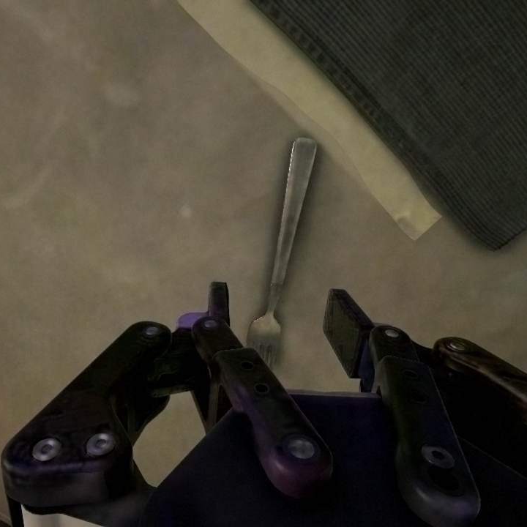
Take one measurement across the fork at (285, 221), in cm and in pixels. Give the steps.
Real size ≈ 15.8 cm
Edge pixels: (261, 344), (302, 137)
Size in pixels = √((302 - 261)² + (344 - 137)²) = 211 px
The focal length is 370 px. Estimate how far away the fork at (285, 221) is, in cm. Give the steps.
Distance from the camera = focal length × real size / size in pixels = 370 × 15.8 / 211 = 27.7 cm
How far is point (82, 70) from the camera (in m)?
0.23
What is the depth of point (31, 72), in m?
0.23
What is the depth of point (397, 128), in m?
0.24
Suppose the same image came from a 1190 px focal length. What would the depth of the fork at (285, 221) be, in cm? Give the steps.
Distance from the camera = focal length × real size / size in pixels = 1190 × 15.8 / 211 = 89.1 cm
